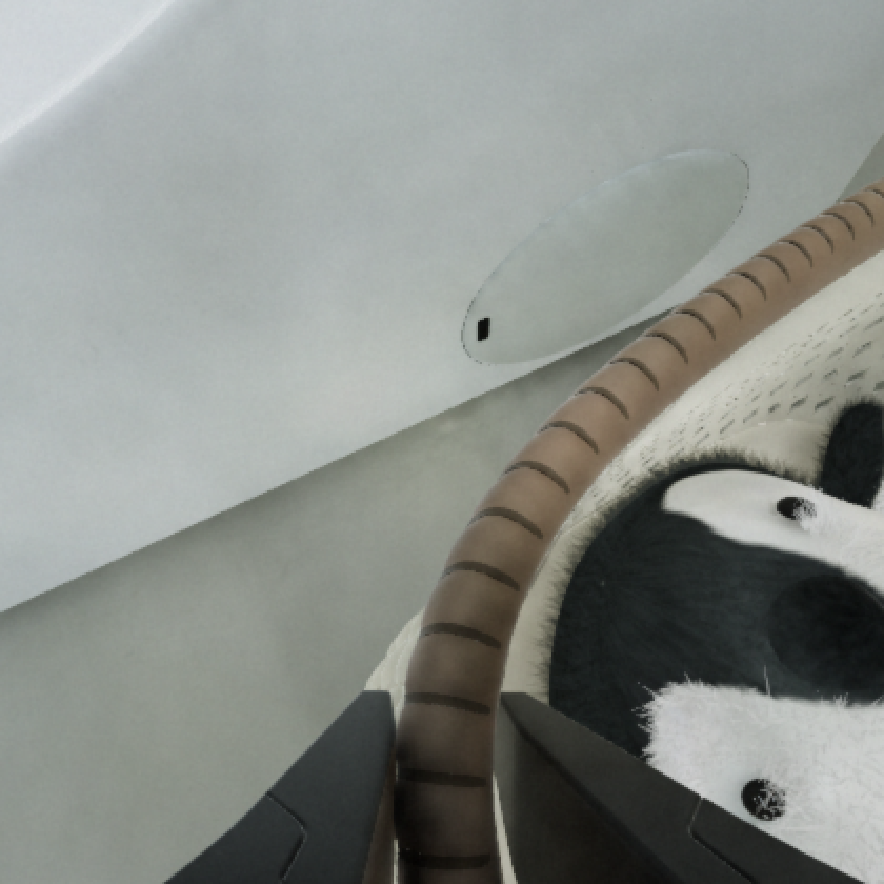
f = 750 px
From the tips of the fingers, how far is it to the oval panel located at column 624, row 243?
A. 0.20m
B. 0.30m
A. 0.20m
